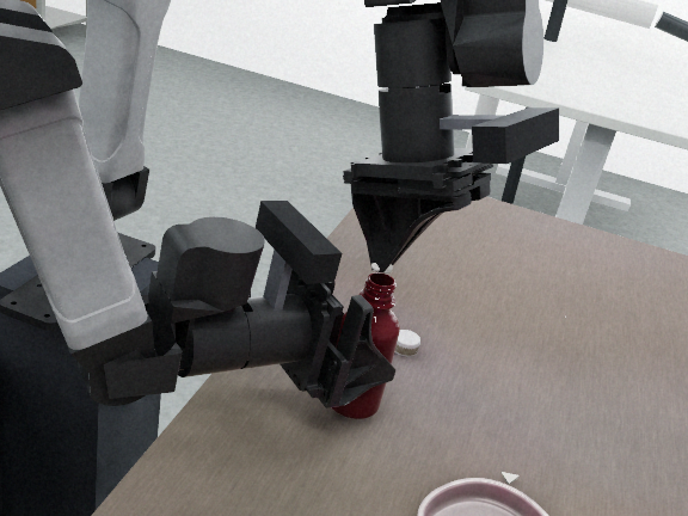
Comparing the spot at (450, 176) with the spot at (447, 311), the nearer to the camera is the spot at (450, 176).
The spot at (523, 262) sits 1.074 m from the camera.
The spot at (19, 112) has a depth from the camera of 0.416 m.
